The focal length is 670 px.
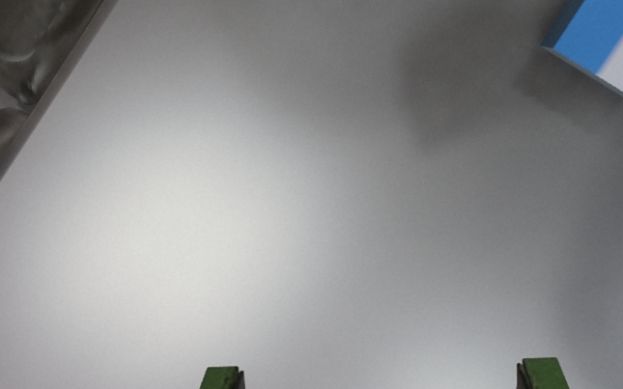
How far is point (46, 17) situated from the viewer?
0.329m

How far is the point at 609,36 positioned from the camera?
213mm

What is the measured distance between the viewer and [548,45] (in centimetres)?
22.5

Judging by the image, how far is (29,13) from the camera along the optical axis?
33.0 centimetres

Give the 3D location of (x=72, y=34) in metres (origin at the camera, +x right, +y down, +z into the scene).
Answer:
(-0.114, -0.077, 0.325)

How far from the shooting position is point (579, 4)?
0.708 ft

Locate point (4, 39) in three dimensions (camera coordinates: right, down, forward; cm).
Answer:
(-15.1, -7.7, 33.6)

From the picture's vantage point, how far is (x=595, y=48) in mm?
215

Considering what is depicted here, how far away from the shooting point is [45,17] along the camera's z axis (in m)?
0.329

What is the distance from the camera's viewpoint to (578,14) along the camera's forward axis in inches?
8.38

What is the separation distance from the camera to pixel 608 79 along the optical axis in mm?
217

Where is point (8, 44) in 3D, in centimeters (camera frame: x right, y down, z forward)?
(-14.9, -7.4, 33.6)
